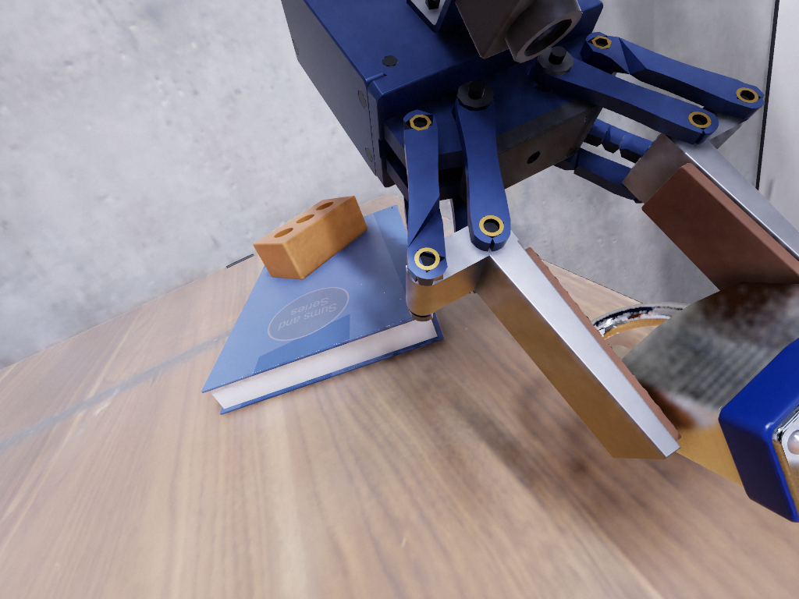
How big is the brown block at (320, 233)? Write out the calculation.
Real size ≈ 11.1 cm
Opposite edges: (266, 268), (360, 209)
Size in pixels = sqrt((360 - 266)^2 + (268 - 209)^2) = 111 px
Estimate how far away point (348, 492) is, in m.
0.177
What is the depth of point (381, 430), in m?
0.201
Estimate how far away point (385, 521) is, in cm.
16.0
